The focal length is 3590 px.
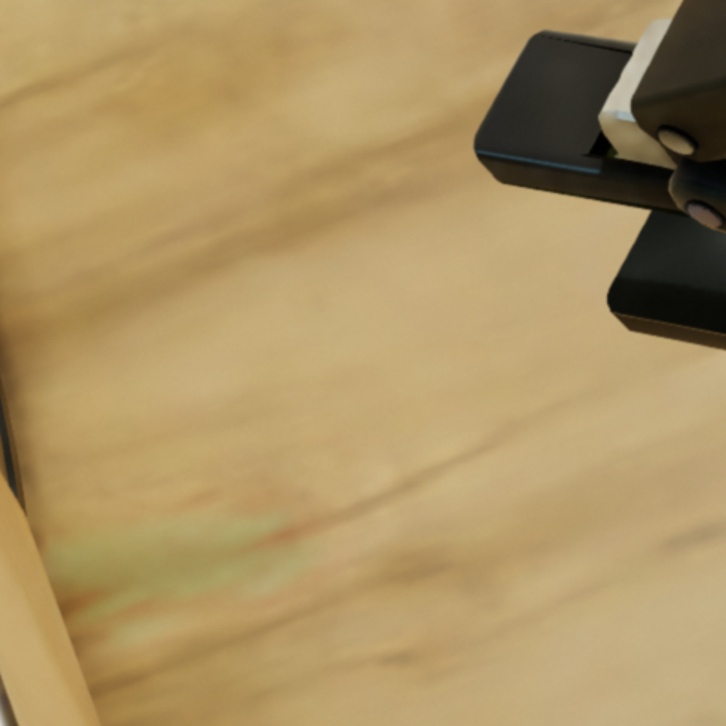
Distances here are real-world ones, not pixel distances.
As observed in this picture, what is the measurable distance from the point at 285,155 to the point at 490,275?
10.0cm

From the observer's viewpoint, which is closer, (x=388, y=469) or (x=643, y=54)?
(x=643, y=54)

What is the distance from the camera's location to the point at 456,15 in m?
1.485

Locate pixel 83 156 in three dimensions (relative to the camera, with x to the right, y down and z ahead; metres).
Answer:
(-0.115, -0.085, 1.478)

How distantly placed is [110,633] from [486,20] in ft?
0.982

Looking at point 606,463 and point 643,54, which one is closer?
point 643,54

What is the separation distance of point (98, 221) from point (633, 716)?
30.1 cm

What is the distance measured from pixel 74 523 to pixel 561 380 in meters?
0.201

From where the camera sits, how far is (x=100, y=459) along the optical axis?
1.430 m

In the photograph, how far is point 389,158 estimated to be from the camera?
1465mm

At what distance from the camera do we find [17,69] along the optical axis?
1.496 metres

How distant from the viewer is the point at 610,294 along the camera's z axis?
521 mm

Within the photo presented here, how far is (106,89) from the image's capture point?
1488mm

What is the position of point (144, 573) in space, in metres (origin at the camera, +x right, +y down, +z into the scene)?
(-0.086, 0.083, 1.411)

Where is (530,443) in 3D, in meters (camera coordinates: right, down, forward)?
(0.066, 0.032, 1.415)

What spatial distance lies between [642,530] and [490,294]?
116mm

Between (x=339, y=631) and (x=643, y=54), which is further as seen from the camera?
(x=339, y=631)

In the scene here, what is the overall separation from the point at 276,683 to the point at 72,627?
85mm

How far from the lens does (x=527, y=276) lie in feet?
4.726

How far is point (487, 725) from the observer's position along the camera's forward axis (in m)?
1.376

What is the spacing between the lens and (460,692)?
1.382 meters
